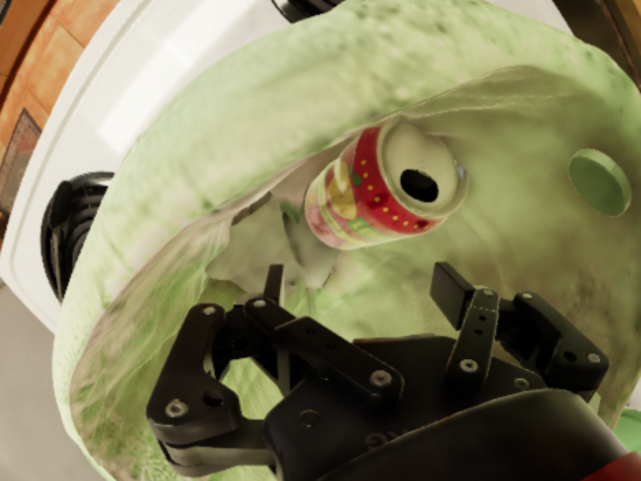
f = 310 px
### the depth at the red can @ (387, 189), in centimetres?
13.6 centimetres

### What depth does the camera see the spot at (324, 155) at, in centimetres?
24.4 centimetres

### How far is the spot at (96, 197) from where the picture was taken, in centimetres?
25.1 centimetres

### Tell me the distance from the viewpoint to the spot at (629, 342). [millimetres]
84 millimetres

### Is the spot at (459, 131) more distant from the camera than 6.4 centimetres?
yes

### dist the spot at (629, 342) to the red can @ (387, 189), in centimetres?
13.7 centimetres

